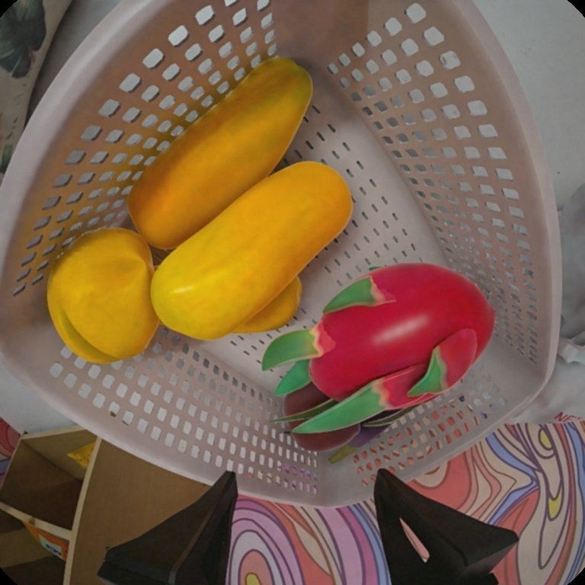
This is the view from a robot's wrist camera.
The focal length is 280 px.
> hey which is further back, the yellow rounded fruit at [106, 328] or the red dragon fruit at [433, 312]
The red dragon fruit.
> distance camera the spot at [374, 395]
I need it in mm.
127 mm.
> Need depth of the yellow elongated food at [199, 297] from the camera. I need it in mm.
101 mm.
